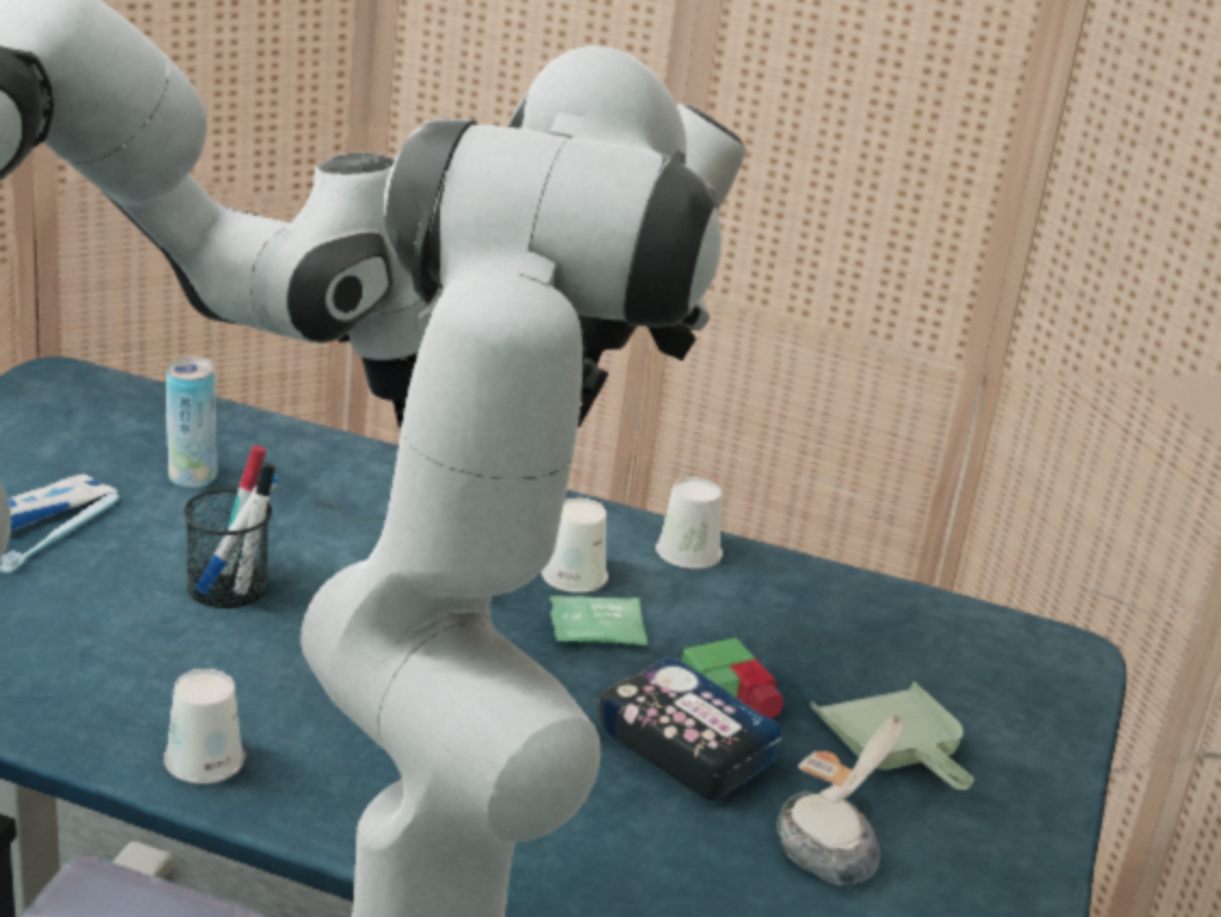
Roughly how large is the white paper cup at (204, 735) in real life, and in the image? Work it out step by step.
Actual size ≈ 10.2 cm
Edge pixels: (204, 669), (204, 782)
Size in pixels = 782 - 669 = 113 px
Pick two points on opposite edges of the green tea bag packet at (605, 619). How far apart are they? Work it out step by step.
Actual size ≈ 9.6 cm
Edge pixels: (552, 618), (642, 621)
Size in pixels = √((642 - 552)² + (621 - 618)²) = 90 px
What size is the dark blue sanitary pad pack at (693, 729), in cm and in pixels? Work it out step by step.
Actual size ≈ 15.4 cm
Edge pixels: (621, 681), (757, 772)
Size in pixels = √((757 - 621)² + (772 - 681)²) = 164 px
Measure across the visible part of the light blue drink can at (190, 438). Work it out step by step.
Actual size ≈ 15.1 cm
Edge pixels: (189, 356), (192, 487)
Size in pixels = √((192 - 189)² + (487 - 356)²) = 131 px
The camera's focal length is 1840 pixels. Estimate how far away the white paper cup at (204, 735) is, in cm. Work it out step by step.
Depth = focal length · actual size / size in pixels = 1840 · 10.2 / 113 = 166.1 cm
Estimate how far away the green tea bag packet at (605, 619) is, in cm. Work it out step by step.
Depth = focal length · actual size / size in pixels = 1840 · 9.6 / 90 = 196.3 cm
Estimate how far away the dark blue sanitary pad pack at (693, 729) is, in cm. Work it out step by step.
Depth = focal length · actual size / size in pixels = 1840 · 15.4 / 164 = 172.8 cm
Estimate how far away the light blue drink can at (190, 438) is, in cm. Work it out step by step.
Depth = focal length · actual size / size in pixels = 1840 · 15.1 / 131 = 212.1 cm
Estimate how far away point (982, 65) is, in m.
2.37
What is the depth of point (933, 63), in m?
2.40
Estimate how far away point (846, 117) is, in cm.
248.3
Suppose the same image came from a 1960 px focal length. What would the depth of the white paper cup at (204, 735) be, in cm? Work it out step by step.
Depth = focal length · actual size / size in pixels = 1960 · 10.2 / 113 = 176.9 cm
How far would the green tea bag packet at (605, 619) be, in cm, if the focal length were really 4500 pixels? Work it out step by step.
Depth = focal length · actual size / size in pixels = 4500 · 9.6 / 90 = 480.0 cm
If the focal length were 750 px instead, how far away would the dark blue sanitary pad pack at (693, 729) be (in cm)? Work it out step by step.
Depth = focal length · actual size / size in pixels = 750 · 15.4 / 164 = 70.4 cm
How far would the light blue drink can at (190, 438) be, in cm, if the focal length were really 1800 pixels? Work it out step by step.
Depth = focal length · actual size / size in pixels = 1800 · 15.1 / 131 = 207.5 cm
